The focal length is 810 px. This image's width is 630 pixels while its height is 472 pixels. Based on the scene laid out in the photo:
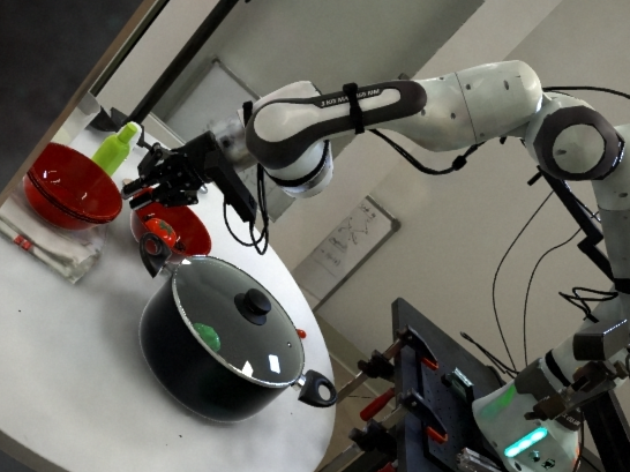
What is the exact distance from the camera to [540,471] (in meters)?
1.339

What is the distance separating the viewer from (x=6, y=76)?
0.510 metres

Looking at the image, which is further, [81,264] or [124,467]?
[81,264]

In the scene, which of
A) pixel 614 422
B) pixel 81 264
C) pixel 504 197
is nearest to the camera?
pixel 614 422

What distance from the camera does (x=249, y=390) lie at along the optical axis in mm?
1126

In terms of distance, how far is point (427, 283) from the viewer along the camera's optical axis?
3014 millimetres

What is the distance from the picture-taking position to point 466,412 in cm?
143.6

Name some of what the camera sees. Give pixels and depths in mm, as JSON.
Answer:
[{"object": "red bowl", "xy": [59, 173], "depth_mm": 1298}, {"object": "glass lid", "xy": [218, 313], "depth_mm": 1140}, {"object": "green bottle", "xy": [111, 148], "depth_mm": 1381}, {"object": "black pot", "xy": [234, 396], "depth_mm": 1127}]

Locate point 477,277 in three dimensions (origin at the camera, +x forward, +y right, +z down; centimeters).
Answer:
(297.4, 60.0, 15.4)

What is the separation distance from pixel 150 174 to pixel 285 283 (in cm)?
45.9

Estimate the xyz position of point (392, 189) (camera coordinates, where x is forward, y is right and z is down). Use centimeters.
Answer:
(290.6, 28.1, -16.7)

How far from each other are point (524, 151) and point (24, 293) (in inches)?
81.17

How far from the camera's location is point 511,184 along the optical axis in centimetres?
282.9

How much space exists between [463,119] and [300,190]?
0.262 metres

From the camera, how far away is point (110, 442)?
39.55 inches

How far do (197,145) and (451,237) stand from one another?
71.69 inches

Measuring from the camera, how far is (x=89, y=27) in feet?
1.889

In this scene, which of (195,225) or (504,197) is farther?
(504,197)
